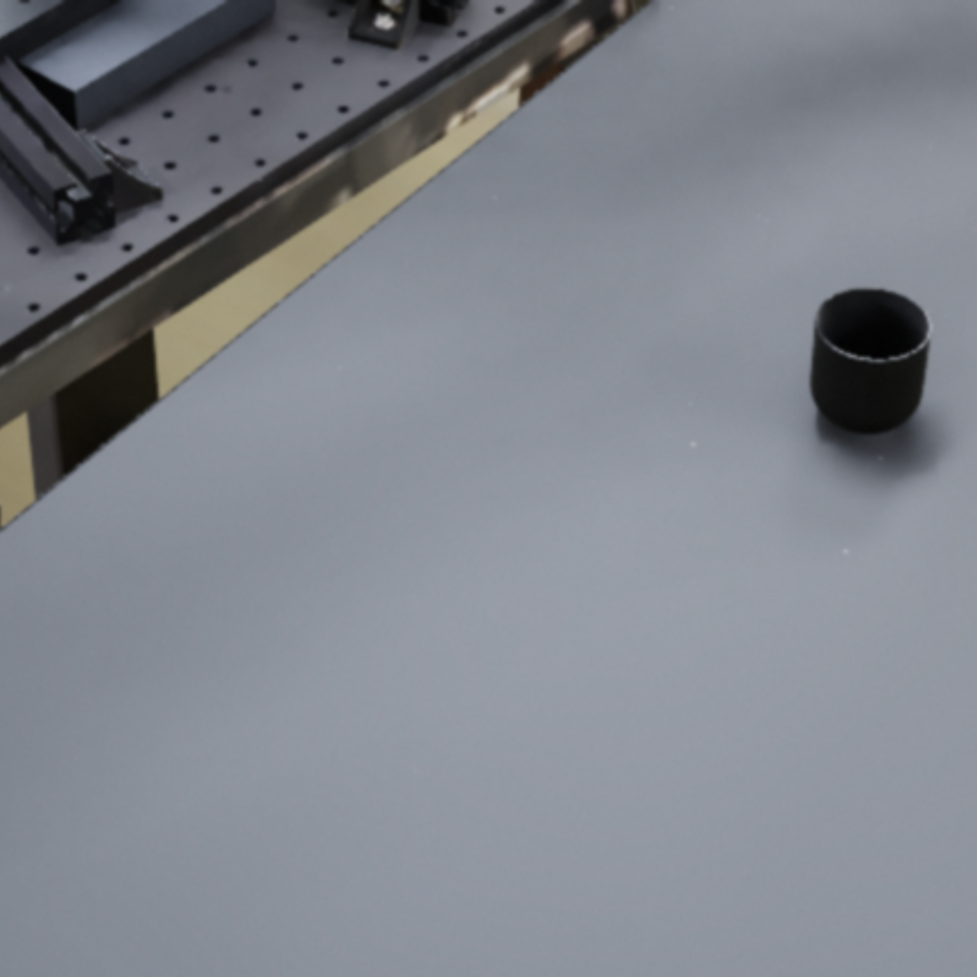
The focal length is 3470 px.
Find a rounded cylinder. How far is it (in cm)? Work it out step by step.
Pixel: (856, 349)
Edges: (863, 433), (876, 287)
Span in the image = sqrt((876 - 863)^2 + (433 - 287)^2) = 147 px
Actual span: about 6.8 cm
Distance from the camera = focal length * actual span / span in the image = 3470 * 6.8 / 147 = 160.5 cm
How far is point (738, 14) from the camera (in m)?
1.828
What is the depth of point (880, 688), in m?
1.457
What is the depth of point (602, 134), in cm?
173.8
